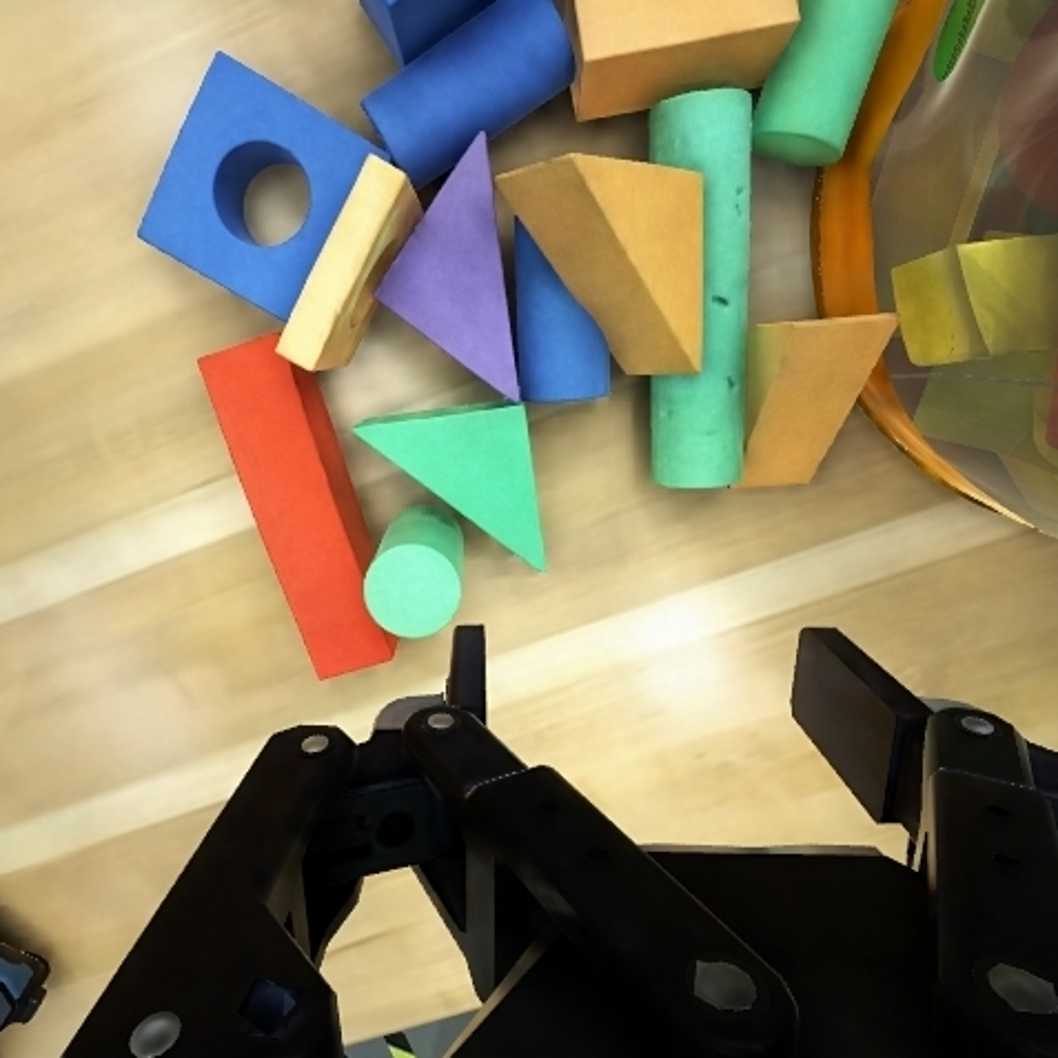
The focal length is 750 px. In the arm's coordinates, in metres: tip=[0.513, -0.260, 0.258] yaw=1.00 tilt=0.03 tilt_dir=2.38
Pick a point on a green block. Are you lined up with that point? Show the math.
Green block: pixel (695, 138)
Spot straight below the gripper: (550, 484)
Gap right in the picture ≈ 0.050 m
Gap up in the picture ≈ 0.139 m
Picture right, in the arm's axes = (cos(yaw), sin(yaw)) = (cos(1.00), sin(1.00)) = (0.540, 0.841)
Picture up, in the arm's axes = (-sin(yaw), cos(yaw)) = (-0.841, 0.540)
Move = gap right * picture right + gap up * picture up = 0.050 * (0.540, 0.841) + 0.139 * (-0.841, 0.540) = (-0.090, 0.117) m
New position = tip + move = (0.513, -0.260) + (-0.090, 0.117) = (0.423, -0.143) m
Distance to move = sqrt((-0.090)^2 + 0.117^2) = 0.148 m
Lined up (within 0.02 m)? 0.148 >= 0.02, so no
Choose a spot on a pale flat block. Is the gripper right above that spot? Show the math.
Pale flat block: pixel (360, 251)
Spot straight below the gripper: (550, 484)
Gap right in the picture ≈ -0.073 m
Gap up in the picture ≈ 0.098 m
Picture right, in the arm's axes = (cos(yaw), sin(yaw)) = (cos(1.00), sin(1.00)) = (0.540, 0.841)
Picture up, in the arm's axes = (-sin(yaw), cos(yaw)) = (-0.841, 0.540)
Move = gap right * picture right + gap up * picture up = -0.073 * (0.540, 0.841) + 0.098 * (-0.841, 0.540) = (-0.122, -0.008) m
New position = tip + move = (0.513, -0.260) + (-0.122, -0.008) = (0.391, -0.268) m
Distance to move = sqrt((-0.122)^2 + (-0.008)^2) = 0.122 m
Lined up (within 0.02 m)? 0.122 >= 0.02, so no
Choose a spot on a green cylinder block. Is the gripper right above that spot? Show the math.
Green cylinder block: pixel (426, 542)
Spot straight below the gripper: (550, 484)
Gap right in the picture ≈ -0.055 m
Gap up in the picture ≈ -0.009 m
Picture right, in the arm's axes = (cos(yaw), sin(yaw)) = (cos(1.00), sin(1.00)) = (0.540, 0.841)
Picture up, in the arm's axes = (-sin(yaw), cos(yaw)) = (-0.841, 0.540)
Move = gap right * picture right + gap up * picture up = -0.055 * (0.540, 0.841) + (-0.009) * (-0.841, 0.540) = (-0.022, -0.051) m
New position = tip + move = (0.513, -0.260) + (-0.022, -0.051) = (0.491, -0.311) m
Distance to move = sqrt((-0.022)^2 + (-0.051)^2) = 0.056 m
Lined up (within 0.02 m)? 0.056 >= 0.02, so no
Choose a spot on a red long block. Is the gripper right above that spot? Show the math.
Red long block: pixel (304, 444)
Spot straight below the gripper: (550, 484)
Gap right in the picture ≈ -0.106 m
Gap up in the picture ≈ 0.027 m
Picture right, in the arm's axes = (cos(yaw), sin(yaw)) = (cos(1.00), sin(1.00)) = (0.540, 0.841)
Picture up, in the arm's axes = (-sin(yaw), cos(yaw)) = (-0.841, 0.540)
Move = gap right * picture right + gap up * picture up = -0.106 * (0.540, 0.841) + 0.027 * (-0.841, 0.540) = (-0.080, -0.075) m
New position = tip + move = (0.513, -0.260) + (-0.080, -0.075) = (0.433, -0.335) m
Distance to move = sqrt((-0.080)^2 + (-0.075)^2) = 0.110 m
Lined up (within 0.02 m)? 0.110 >= 0.02, so no
